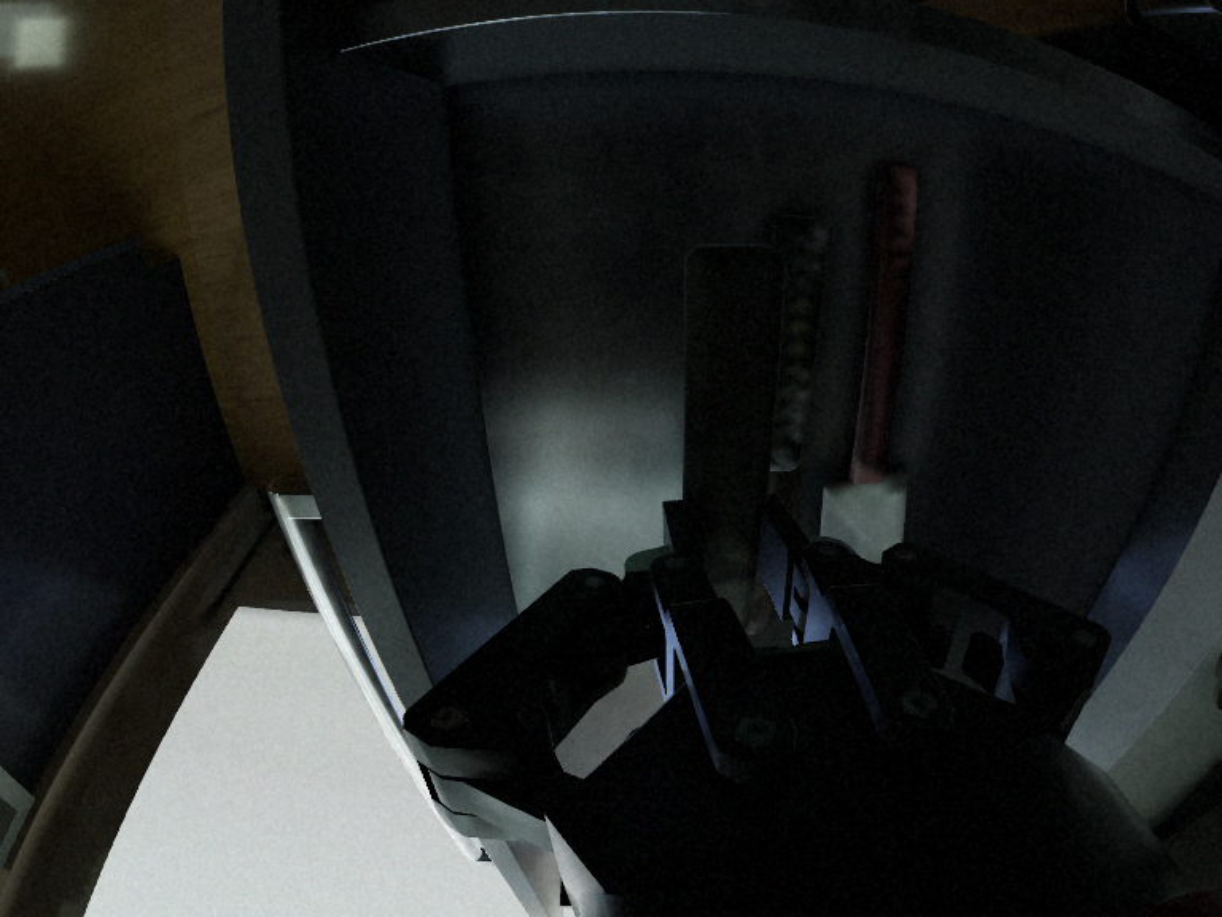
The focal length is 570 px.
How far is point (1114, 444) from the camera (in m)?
0.286
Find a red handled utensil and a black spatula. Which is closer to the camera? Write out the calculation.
Red handled utensil: pixel (852, 513), depth: about 29.3 cm
Black spatula: pixel (721, 322), depth: about 12.8 cm
Comparison: 12.8 < 29.3
Closer to the camera: black spatula
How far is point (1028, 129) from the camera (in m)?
0.195
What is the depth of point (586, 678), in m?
0.122
